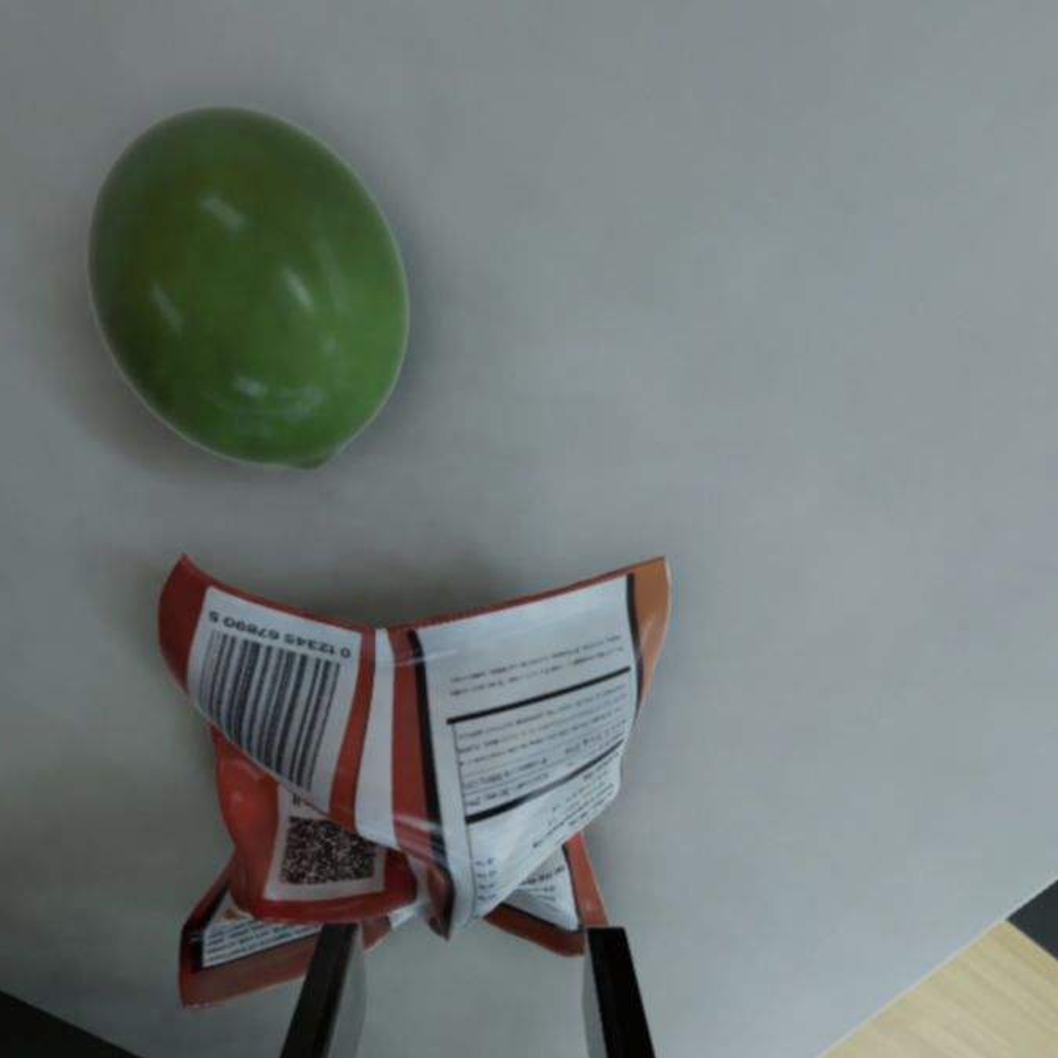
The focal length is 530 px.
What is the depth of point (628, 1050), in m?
0.08
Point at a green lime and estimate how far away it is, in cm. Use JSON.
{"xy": [298, 349], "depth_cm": 8.6}
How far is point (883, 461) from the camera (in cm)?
14.6
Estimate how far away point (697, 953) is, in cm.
19.1
